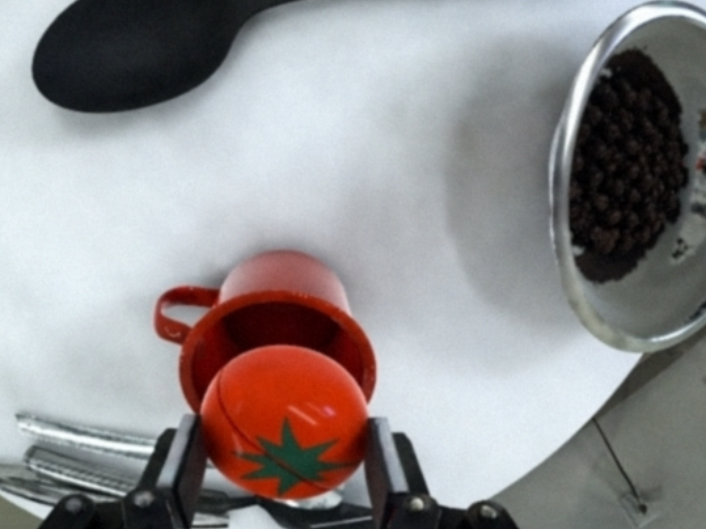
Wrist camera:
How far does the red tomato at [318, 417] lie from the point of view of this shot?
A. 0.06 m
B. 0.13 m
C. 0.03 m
B. 0.13 m
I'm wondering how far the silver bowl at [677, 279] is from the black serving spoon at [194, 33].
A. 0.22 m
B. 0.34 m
B. 0.34 m
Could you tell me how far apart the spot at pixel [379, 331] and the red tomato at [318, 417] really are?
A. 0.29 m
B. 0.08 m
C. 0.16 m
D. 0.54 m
C. 0.16 m
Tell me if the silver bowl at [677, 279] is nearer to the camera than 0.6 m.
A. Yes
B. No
A. Yes
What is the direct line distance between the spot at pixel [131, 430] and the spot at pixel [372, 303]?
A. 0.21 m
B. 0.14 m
A. 0.21 m
